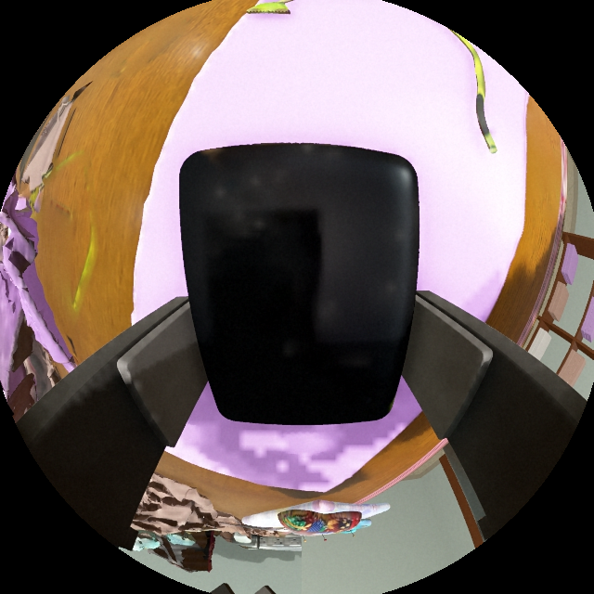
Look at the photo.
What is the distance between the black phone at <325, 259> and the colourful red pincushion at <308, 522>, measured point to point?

24.6cm

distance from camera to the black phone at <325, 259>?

5.0cm

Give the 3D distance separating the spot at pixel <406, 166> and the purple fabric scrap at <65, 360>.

22.0cm

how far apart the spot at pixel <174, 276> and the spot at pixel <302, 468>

15.7cm

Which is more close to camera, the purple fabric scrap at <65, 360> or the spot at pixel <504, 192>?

The spot at pixel <504, 192>

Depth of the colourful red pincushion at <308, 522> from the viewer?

12.6cm

